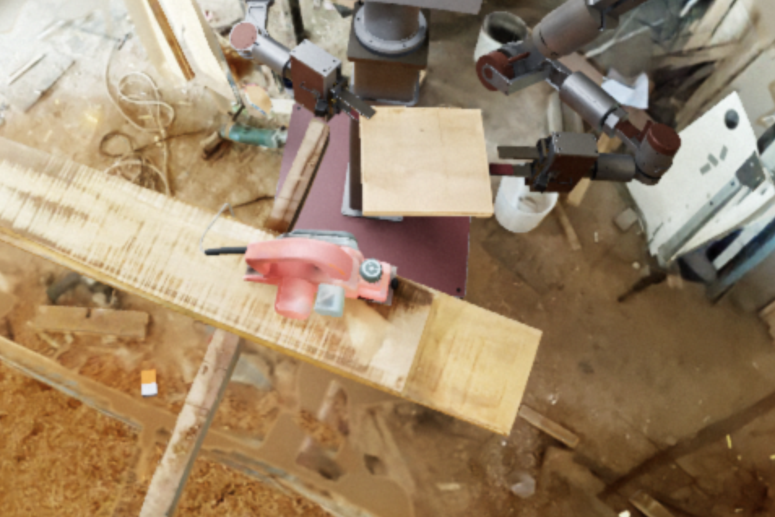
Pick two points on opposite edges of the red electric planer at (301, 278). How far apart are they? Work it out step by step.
Real span ≈ 16.2 cm
Edge pixels: (298, 229), (305, 318)
Span in pixels = √((305 - 298)² + (318 - 229)²) = 89 px
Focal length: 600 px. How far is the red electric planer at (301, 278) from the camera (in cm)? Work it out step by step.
Depth = focal length · real span / span in pixels = 600 · 16.2 / 89 = 109.2 cm
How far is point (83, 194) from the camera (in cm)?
116.9
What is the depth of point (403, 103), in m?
1.162
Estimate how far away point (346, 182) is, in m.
1.731
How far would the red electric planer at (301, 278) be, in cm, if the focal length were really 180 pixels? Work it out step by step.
Depth = focal length · real span / span in pixels = 180 · 16.2 / 89 = 32.8 cm
